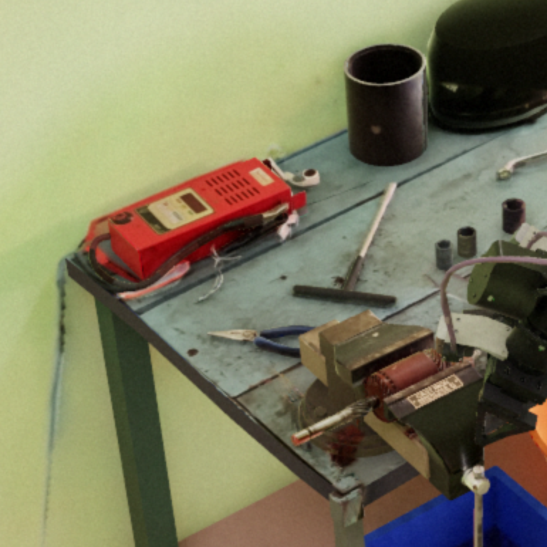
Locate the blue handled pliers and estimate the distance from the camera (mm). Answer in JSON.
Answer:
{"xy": [266, 338], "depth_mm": 2992}

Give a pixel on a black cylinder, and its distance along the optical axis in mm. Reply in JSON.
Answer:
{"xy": [392, 70], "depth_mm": 3343}

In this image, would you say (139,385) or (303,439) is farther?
(139,385)

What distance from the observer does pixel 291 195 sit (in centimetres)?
324.0

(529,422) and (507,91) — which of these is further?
(507,91)

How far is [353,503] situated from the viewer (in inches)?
107.58

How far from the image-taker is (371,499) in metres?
2.766

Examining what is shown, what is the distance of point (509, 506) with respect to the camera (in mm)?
3449

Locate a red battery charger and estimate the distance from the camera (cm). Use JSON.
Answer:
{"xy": [256, 189], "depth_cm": 318.6}

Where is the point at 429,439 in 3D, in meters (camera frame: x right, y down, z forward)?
(0.190, 0.203, 2.617)

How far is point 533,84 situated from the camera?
10.848 feet

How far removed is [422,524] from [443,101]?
2.200ft

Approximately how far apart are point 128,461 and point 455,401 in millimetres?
902

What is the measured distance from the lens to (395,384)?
104.43 inches

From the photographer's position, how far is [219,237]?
315.9 cm

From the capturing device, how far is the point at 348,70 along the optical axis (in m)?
3.290

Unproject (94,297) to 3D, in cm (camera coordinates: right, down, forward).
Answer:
(-26.9, 3.6, 323.5)

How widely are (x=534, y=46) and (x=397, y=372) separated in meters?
0.810

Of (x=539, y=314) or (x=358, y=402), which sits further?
(x=358, y=402)

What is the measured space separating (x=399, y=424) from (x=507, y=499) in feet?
2.602
